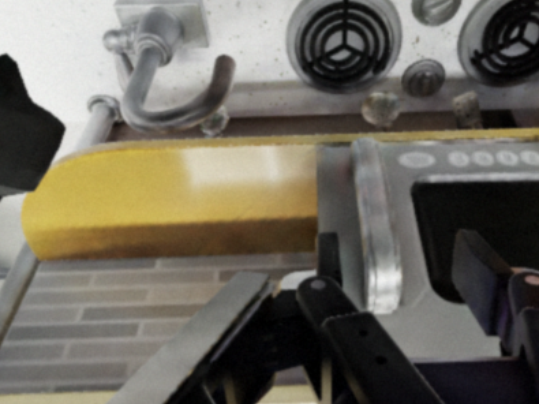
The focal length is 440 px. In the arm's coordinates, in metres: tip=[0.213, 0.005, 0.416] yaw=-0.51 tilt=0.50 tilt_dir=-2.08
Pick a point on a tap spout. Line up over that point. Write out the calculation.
Tap spout: at (130, 105)
Where the gripper would land: above the picture
Error right in the picture ≈ -0.186 m
Error up in the picture ≈ -0.083 m
Picture right, in the arm's axes = (cos(yaw), sin(yaw)) = (cos(-0.51), sin(-0.51)) = (0.873, -0.488)
Picture up, in the arm's axes = (-sin(yaw), cos(yaw)) = (0.488, 0.873)
Move = error right · picture right + error up · picture up = -0.186 · (0.873, -0.488) + (-0.083) · (0.488, 0.873) = (-0.203, 0.018) m
Target = tip + move = (0.213, 0.005) + (-0.203, 0.018) = (0.010, 0.023) m
Length of the move = √((-0.203)² + 0.018²) = 0.204 m
Already lined up (within 0.02 m)? 0.204 ≥ 0.02, so no
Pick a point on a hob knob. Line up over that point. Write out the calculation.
Hob knob: at (426, 81)
Where the gripper would land: above the picture
Error right in the picture ≈ 0.107 m
Error up in the picture ≈ -0.160 m
Picture right, in the arm's axes = (cos(yaw), sin(yaw)) = (cos(-0.51), sin(-0.51)) = (0.873, -0.488)
Picture up, in the arm's axes = (-sin(yaw), cos(yaw)) = (0.488, 0.873)
Move = error right · picture right + error up · picture up = 0.107 · (0.873, -0.488) + (-0.160) · (0.488, 0.873) = (0.015, -0.192) m
Target = tip + move = (0.213, 0.005) + (0.015, -0.192) = (0.228, -0.187) m
Length of the move = √(0.015² + (-0.192)²) = 0.193 m
Already lined up (within 0.02 m)? 0.193 ≥ 0.02, so no
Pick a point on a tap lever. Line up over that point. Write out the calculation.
Tap lever: at (118, 44)
Where the gripper would land: above the picture
Error right in the picture ≈ -0.232 m
Error up in the picture ≈ -0.091 m
Picture right, in the arm's axes = (cos(yaw), sin(yaw)) = (cos(-0.51), sin(-0.51)) = (0.873, -0.488)
Picture up, in the arm's axes = (-sin(yaw), cos(yaw)) = (0.488, 0.873)
Move = error right · picture right + error up · picture up = -0.232 · (0.873, -0.488) + (-0.091) · (0.488, 0.873) = (-0.247, 0.034) m
Target = tip + move = (0.213, 0.005) + (-0.247, 0.034) = (-0.034, 0.039) m
Length of the move = √((-0.247)² + 0.034²) = 0.249 m
Already lined up (within 0.02 m)? 0.249 ≥ 0.02, so no
